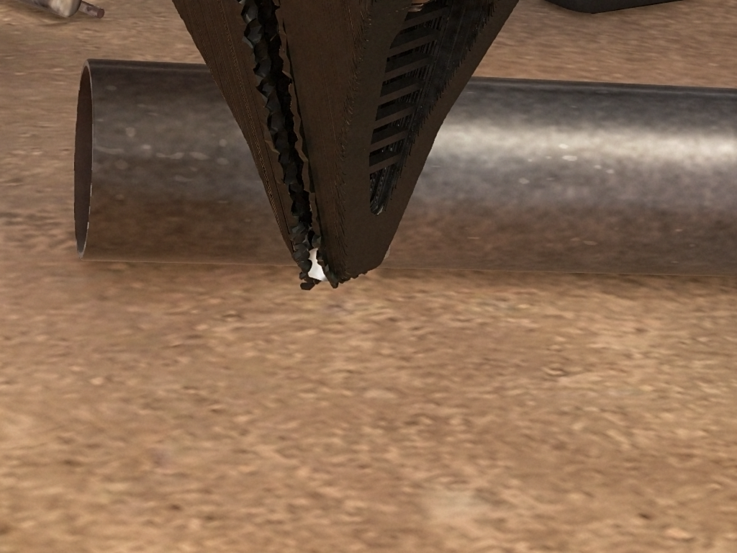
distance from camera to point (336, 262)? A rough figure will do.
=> about 0.42 meters
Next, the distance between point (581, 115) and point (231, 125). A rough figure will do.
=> about 0.10 meters
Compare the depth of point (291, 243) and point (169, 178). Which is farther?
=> point (169, 178)
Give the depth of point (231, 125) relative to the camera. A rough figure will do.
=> about 0.58 meters
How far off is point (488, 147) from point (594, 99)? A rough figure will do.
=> about 0.04 meters
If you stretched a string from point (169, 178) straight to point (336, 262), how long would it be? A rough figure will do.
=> about 0.17 meters
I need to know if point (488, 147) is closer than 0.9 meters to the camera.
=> yes
